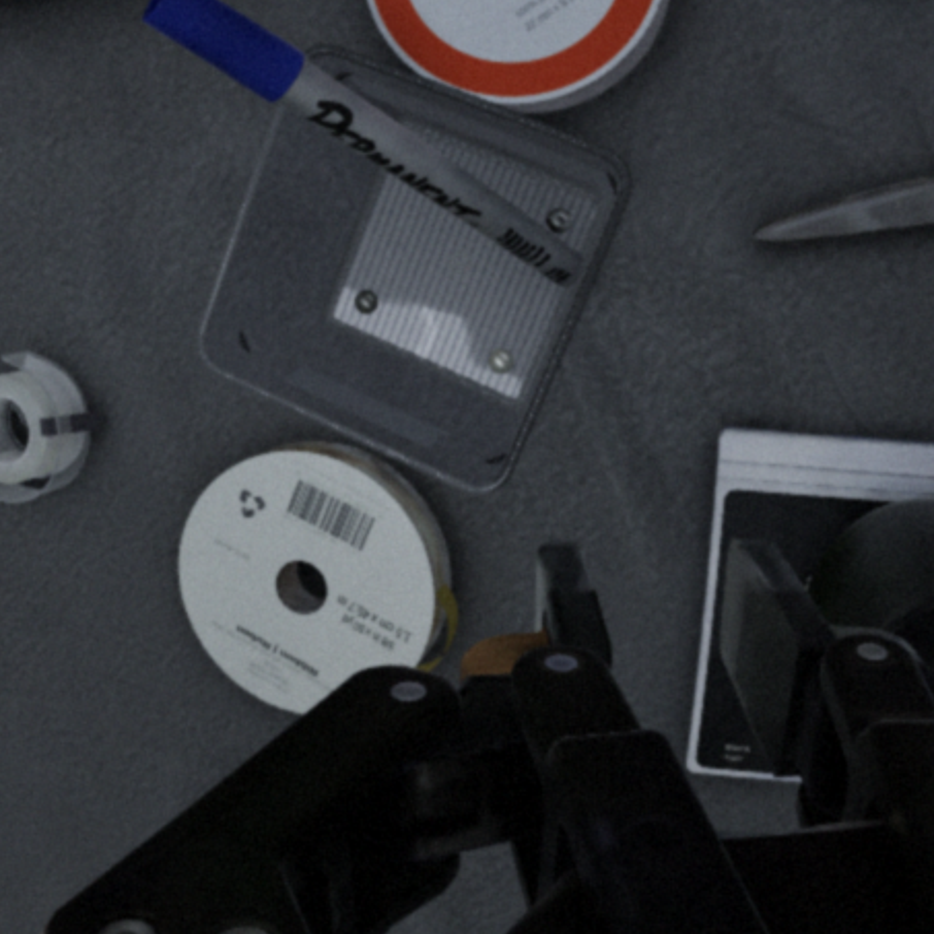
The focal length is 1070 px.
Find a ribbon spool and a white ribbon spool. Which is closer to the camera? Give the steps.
Ribbon spool: at (584, 46), depth: about 31.2 cm
White ribbon spool: at (337, 518), depth: about 37.0 cm
Depths: 31.2 < 37.0
Closer: ribbon spool
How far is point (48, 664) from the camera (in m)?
0.444
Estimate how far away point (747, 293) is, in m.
0.335
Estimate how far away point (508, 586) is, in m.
0.380
